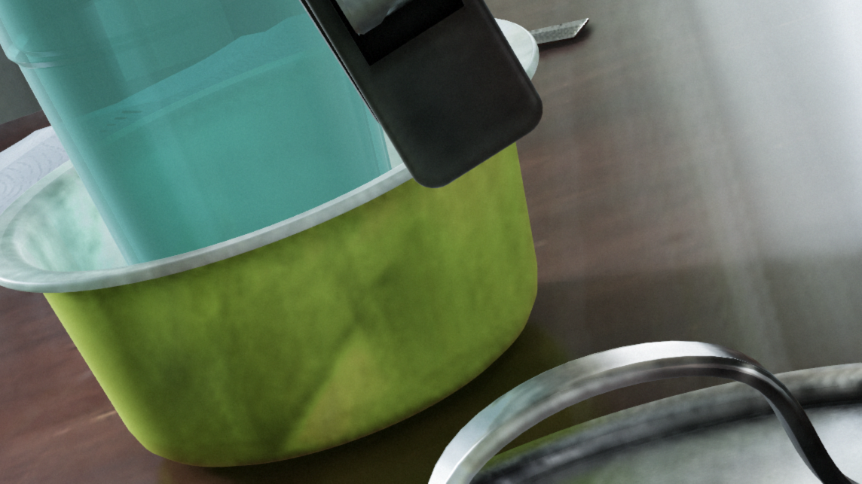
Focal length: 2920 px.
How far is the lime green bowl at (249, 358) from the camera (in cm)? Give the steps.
Physical span ≈ 10.4 cm
Opposite edges: (61, 321), (537, 276)
Apparent span = √((537 - 61)² + (321 - 276)²) = 478 px
Depth = focal length · physical span / apparent span = 2920 · 10.4 / 478 = 63.5 cm
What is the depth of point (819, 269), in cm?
63.2
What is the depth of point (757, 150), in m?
0.726
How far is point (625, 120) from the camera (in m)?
0.793
